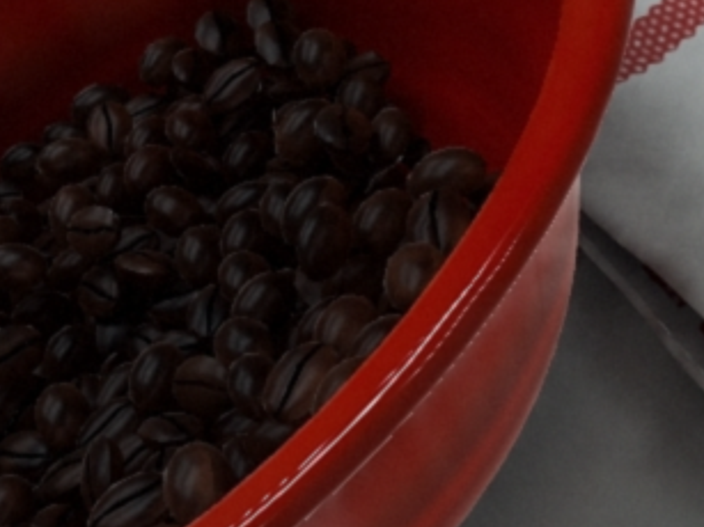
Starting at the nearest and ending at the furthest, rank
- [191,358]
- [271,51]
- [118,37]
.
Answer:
[191,358] < [271,51] < [118,37]

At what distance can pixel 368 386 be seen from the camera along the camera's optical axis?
0.110 meters

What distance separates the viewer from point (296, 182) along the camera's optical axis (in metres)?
0.204

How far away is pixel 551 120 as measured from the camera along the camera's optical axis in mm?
122

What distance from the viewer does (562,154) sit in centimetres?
11.8

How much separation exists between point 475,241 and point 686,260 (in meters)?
0.057

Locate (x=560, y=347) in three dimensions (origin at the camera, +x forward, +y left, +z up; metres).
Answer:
(0.183, -0.027, -0.011)

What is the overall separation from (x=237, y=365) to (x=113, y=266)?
5.1cm

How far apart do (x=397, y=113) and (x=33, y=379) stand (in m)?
0.063

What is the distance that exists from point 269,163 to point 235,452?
0.059m

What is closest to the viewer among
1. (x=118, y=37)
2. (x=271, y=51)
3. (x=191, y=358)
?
(x=191, y=358)

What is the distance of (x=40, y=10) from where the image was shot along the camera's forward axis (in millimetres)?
234

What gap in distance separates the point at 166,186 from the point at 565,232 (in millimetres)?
77

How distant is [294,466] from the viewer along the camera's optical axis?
0.108 m

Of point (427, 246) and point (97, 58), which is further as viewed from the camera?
point (97, 58)

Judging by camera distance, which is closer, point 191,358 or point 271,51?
point 191,358

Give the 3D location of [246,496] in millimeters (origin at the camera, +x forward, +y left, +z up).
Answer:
(108, 8, -18)

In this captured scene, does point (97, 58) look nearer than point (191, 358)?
No

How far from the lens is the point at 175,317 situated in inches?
7.75

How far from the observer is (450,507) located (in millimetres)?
144

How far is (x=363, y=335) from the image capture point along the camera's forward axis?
0.155 meters

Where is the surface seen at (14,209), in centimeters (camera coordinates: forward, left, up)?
(22.4, 5.5, 0.9)

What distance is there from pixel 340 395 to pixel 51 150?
0.122m
